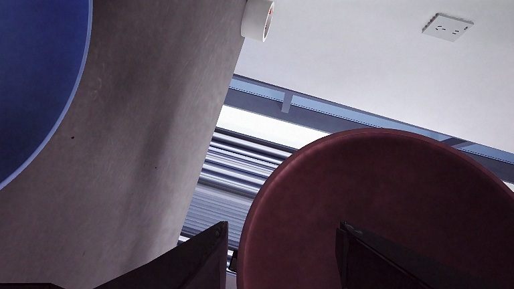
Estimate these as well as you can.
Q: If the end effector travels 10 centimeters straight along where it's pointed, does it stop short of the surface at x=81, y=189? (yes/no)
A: Yes.
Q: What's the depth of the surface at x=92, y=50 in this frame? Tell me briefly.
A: The camera is 29.7 centimeters from the surface at x=92, y=50.
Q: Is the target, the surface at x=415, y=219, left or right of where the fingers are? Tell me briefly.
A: Right, that's it.
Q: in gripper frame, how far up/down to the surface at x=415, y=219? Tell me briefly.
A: You'd move 3.9 centimeters down.
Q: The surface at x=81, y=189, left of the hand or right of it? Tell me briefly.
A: The surface at x=81, y=189? left.
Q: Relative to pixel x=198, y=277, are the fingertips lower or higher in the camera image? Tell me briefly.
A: The fingertips are higher in the camera image.
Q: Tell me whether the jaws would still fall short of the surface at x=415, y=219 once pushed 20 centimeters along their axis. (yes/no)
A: No.
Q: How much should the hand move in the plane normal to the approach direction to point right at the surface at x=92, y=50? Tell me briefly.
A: Move the gripper 15.3 centimeters left and 7.3 centimeters up.
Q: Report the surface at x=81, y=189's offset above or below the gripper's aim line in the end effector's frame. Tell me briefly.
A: It's 6.4 centimeters down.
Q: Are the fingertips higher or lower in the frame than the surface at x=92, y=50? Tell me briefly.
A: In the frame, the fingertips appear lower than the surface at x=92, y=50.
